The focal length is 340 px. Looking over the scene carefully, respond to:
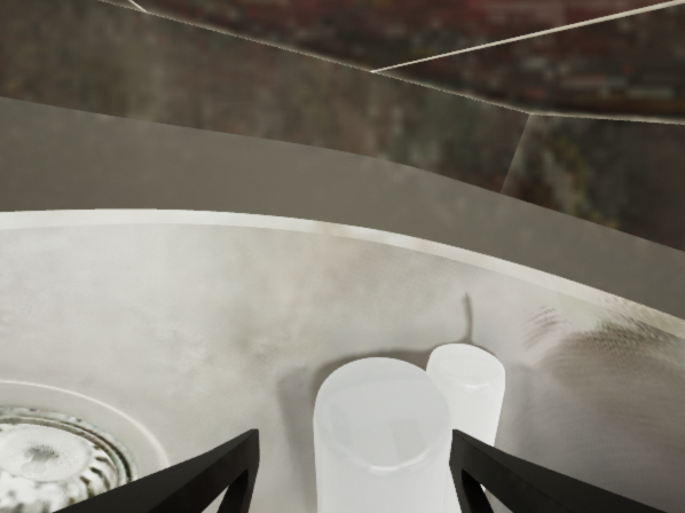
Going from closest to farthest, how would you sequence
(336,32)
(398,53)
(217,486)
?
(217,486) → (336,32) → (398,53)

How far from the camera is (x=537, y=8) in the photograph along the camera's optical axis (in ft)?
0.639

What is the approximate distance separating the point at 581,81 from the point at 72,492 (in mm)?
504

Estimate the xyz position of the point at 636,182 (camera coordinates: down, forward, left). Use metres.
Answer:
(-0.104, 0.480, -0.414)

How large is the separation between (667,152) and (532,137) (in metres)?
0.255

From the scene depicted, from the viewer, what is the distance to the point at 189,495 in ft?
0.258

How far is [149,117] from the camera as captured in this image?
56.4cm

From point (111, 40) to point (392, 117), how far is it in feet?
1.484

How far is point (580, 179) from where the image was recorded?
0.565m

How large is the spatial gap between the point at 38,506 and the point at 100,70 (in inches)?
22.75

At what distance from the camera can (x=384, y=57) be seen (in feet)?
1.474

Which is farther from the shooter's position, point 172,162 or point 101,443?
point 101,443

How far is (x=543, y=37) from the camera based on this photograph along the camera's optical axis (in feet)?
0.783

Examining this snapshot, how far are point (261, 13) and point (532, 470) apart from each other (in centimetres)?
42.7

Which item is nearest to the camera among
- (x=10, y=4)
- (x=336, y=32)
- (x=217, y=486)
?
(x=217, y=486)

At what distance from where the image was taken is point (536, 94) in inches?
18.29

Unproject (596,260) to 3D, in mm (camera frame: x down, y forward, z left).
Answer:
(0, 19, -14)

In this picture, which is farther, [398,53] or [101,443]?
[398,53]

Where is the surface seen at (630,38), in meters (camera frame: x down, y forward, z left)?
(-0.132, 0.206, -0.174)

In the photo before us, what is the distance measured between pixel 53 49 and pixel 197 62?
0.194 metres

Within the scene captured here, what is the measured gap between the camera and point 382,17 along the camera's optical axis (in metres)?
0.279

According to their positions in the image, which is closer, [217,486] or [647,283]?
[647,283]

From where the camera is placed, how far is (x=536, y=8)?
0.640ft
